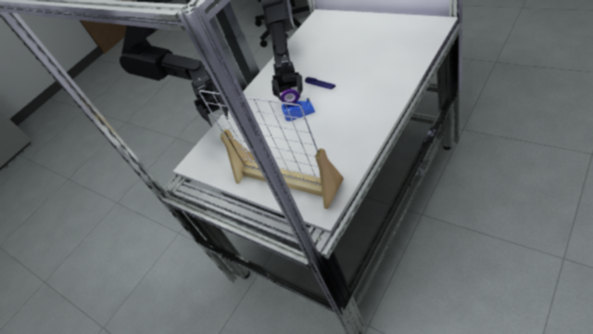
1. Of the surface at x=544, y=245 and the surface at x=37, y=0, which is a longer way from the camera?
The surface at x=544, y=245.
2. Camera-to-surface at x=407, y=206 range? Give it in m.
~1.89 m.
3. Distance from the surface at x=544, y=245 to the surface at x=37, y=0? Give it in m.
~1.96 m.
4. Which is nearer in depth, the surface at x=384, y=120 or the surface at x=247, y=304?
The surface at x=384, y=120.
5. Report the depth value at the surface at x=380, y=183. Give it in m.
~2.25 m.
